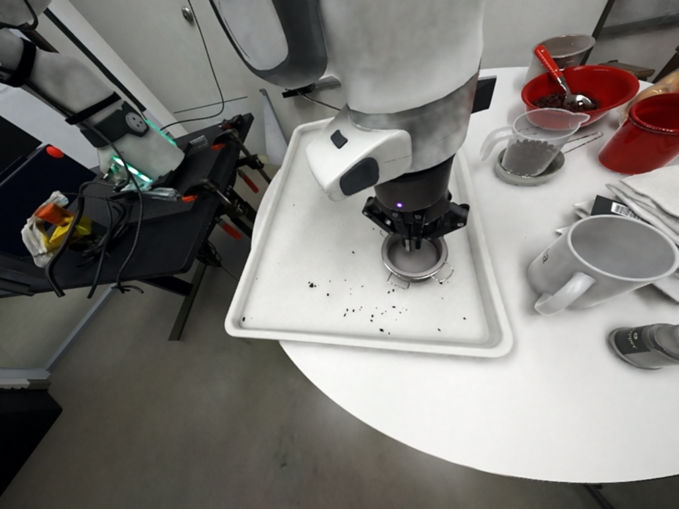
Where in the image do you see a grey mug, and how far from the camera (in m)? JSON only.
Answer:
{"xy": [575, 275], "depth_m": 0.230}

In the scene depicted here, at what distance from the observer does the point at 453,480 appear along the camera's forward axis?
0.707 meters

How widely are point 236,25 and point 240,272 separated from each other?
1464mm

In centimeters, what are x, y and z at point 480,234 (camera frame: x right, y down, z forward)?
(22.1, -3.1, 32.8)

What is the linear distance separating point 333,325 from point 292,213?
296mm

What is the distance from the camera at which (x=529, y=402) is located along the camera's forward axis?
247 mm

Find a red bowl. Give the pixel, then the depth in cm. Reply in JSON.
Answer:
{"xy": [605, 89], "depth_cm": 40.5}

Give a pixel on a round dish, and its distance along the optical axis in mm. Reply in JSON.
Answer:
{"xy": [559, 164], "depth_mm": 370}

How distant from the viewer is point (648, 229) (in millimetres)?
221

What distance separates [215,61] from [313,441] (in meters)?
2.194

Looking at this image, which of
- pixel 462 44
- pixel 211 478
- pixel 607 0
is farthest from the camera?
pixel 211 478

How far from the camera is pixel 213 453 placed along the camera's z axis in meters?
0.944

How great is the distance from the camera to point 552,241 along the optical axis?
326 mm

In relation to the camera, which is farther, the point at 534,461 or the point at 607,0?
the point at 607,0

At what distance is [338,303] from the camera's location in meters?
0.367

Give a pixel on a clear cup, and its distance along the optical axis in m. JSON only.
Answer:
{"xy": [530, 152], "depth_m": 0.345}

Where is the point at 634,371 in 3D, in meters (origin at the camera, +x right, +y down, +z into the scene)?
(0.333, 0.132, 0.236)

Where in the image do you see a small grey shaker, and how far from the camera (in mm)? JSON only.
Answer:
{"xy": [640, 340], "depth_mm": 219}

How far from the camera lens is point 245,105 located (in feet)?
5.121

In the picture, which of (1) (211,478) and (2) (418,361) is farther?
(1) (211,478)

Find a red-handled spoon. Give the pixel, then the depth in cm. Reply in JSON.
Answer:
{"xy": [550, 64], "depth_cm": 42.8}

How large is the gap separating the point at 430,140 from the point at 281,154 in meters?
1.962

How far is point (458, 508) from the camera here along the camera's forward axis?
676mm
